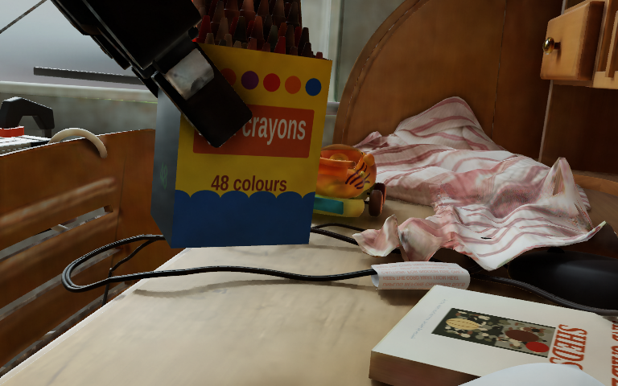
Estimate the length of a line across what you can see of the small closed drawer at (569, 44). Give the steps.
True span ≈ 8.6 cm
Endpoints: (564, 80), (576, 8)
Span in the image = √((576 - 564)² + (80 - 8)²) = 73 px
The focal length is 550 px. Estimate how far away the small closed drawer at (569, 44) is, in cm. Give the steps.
Depth = focal length × true span / span in the image = 550 × 8.6 / 73 = 64.8 cm
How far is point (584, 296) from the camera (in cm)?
35.0
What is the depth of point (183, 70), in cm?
19.7
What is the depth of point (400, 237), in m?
0.428
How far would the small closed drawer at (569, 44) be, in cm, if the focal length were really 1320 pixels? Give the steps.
Depth = focal length × true span / span in the image = 1320 × 8.6 / 73 = 155.5 cm
